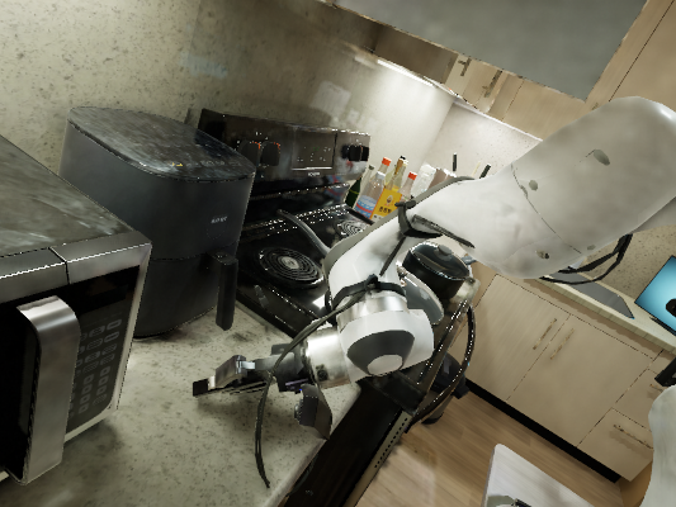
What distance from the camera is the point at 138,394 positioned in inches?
23.39

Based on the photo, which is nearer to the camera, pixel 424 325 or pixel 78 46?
pixel 424 325

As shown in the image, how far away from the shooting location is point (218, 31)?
2.701ft

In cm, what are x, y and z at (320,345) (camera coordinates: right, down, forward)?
(-2.4, 13.0, 57.2)

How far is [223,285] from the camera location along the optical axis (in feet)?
2.250

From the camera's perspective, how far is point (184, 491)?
50.1cm

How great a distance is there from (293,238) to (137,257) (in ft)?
2.376

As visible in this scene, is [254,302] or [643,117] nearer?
[643,117]

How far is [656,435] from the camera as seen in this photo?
473 millimetres

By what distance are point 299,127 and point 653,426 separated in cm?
91.2

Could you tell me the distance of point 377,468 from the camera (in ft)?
2.671

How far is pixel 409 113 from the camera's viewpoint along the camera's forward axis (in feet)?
6.590

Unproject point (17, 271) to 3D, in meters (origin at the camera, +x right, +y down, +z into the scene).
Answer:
(-0.250, 0.014, 0.325)

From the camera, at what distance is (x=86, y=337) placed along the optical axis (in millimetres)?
412

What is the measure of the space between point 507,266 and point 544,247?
3.8cm

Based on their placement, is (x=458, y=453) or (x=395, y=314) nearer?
(x=395, y=314)

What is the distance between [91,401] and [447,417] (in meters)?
2.015
